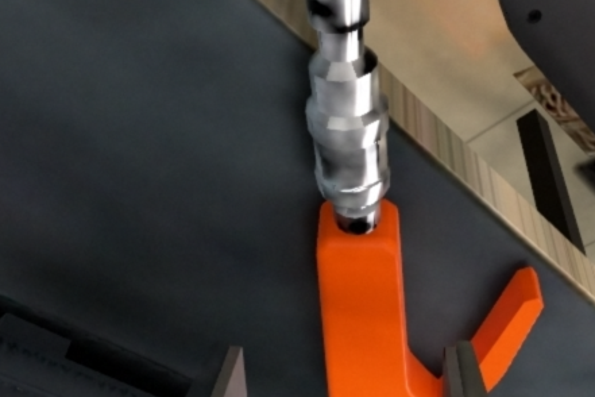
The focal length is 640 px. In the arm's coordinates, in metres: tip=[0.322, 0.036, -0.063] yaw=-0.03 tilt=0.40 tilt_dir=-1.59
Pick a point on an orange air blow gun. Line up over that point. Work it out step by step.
Orange air blow gun: pixel (352, 268)
Spot straight below the gripper: (348, 288)
Offset right in the image: about 0.002 m
Offset up in the image: about 0.010 m
Image right, in the arm's axes = (cos(yaw), sin(yaw)) = (cos(-0.03), sin(-0.03)) = (1.000, -0.030)
Image up, in the arm's axes = (-sin(yaw), cos(yaw)) = (0.030, 1.000)
Move = offset right * image right + offset up * image up = 0.002 * (1.000, -0.030) + 0.010 * (0.030, 1.000) = (0.002, 0.010) m
Goal = tip + move = (0.322, 0.036) + (0.002, 0.010) = (0.324, 0.046) m
Distance to move = sqrt(0.002^2 + 0.010^2) = 0.010 m
Already lined up (within 0.02 m)? 0.010 < 0.02, so yes
